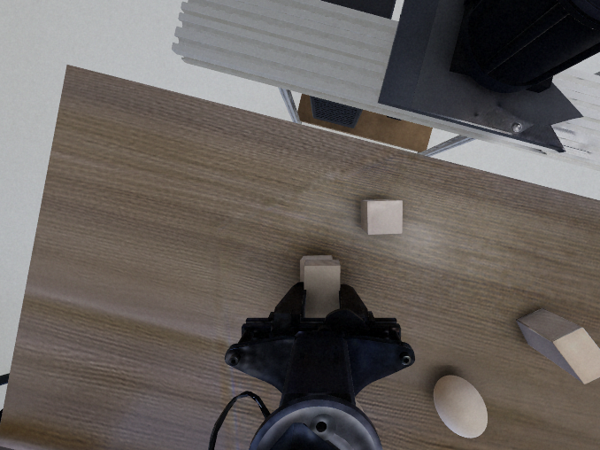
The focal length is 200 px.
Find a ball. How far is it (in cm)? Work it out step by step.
Location: (466, 408)
Edge pixels: (444, 422), (476, 390)
Apparent size = √((476 - 444)² + (422 - 390)²) = 45 px
True size ≈ 4.1 cm
Distance from the camera = focal length · true size / apparent size = 200 · 4.1 / 45 = 18.2 cm
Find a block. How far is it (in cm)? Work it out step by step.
Location: (579, 346)
Edge pixels: (553, 362), (578, 325)
Apparent size = √((578 - 553)² + (362 - 325)²) = 45 px
True size ≈ 4.0 cm
Distance from the camera = focal length · true size / apparent size = 200 · 4.0 / 45 = 17.8 cm
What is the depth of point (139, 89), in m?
0.193
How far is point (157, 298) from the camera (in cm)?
20.3
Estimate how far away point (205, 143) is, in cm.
19.6
